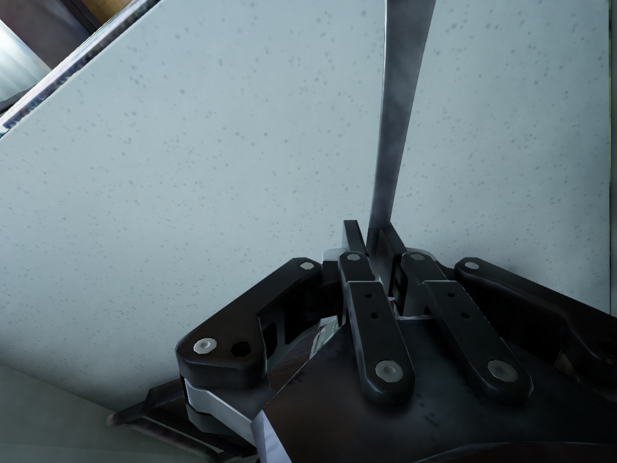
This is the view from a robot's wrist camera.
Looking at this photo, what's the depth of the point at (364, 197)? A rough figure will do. around 27 cm
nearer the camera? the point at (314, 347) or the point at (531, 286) the point at (531, 286)
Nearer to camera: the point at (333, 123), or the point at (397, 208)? the point at (333, 123)
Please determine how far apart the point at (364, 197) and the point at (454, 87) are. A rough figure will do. around 10 cm
